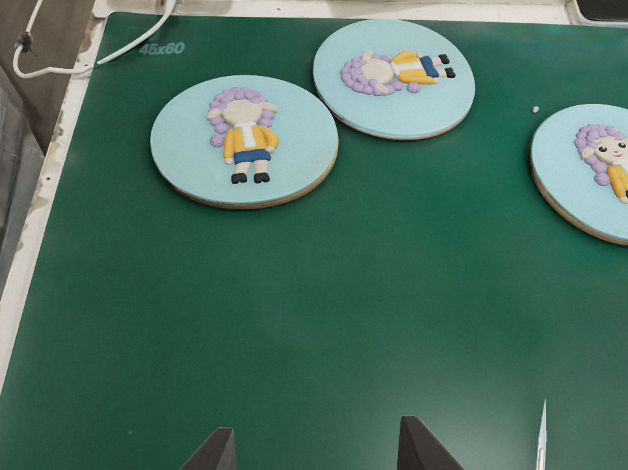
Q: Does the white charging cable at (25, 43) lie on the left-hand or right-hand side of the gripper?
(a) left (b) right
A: (a)
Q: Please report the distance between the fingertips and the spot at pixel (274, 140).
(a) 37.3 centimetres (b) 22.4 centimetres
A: (b)
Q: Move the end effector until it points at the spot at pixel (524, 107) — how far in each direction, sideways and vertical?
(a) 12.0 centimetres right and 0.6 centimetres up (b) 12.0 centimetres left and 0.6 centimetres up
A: (a)
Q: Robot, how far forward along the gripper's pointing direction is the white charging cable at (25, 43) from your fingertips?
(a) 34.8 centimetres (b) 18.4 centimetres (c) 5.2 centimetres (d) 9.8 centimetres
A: (a)
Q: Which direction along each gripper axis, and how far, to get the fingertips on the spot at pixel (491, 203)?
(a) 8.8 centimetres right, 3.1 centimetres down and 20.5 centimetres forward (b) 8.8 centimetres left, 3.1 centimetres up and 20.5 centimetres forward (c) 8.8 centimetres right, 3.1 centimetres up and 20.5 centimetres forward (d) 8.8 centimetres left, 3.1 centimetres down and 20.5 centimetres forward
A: (a)
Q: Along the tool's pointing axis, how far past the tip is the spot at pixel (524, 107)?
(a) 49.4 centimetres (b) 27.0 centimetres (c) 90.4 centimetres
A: (b)
